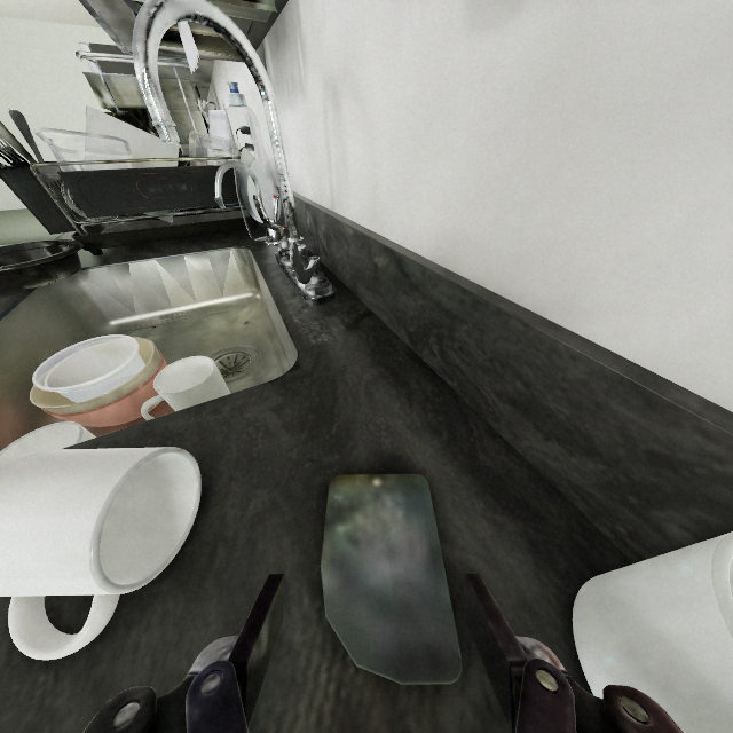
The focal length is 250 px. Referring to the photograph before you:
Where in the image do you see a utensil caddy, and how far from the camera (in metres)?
(60, 223), 0.533 metres

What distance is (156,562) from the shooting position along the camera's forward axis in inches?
5.64

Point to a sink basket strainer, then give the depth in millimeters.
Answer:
(234, 363), 541 millimeters

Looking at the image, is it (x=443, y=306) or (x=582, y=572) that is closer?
(x=582, y=572)

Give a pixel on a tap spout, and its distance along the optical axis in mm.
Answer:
[165, 16], 226 mm

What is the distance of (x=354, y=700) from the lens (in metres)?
0.114

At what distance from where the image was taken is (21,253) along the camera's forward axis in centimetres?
50.3

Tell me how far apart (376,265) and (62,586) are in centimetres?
34.4

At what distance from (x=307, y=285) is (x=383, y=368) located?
197 millimetres

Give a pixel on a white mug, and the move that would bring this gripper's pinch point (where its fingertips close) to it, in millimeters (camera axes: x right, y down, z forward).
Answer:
(140,519), offset (-155, -3, 41)

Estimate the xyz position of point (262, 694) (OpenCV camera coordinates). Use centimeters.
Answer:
(-4.9, 15.4, 11.5)

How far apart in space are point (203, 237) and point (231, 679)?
86.0 centimetres

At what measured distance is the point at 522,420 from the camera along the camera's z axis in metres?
0.189

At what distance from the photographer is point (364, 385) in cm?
26.1

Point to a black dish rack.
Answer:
(124, 186)

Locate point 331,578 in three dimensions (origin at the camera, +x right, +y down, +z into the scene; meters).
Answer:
(-0.018, 0.112, 0.130)

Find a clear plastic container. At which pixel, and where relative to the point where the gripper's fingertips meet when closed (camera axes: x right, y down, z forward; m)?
(94, 149), offset (-0.551, -0.542, 0.370)

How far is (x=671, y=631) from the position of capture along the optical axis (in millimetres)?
82

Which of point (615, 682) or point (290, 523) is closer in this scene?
point (615, 682)

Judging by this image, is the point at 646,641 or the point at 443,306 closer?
the point at 646,641

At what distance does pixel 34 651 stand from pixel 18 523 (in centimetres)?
6.4

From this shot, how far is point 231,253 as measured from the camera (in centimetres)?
62.5

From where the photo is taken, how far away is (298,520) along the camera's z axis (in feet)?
0.552
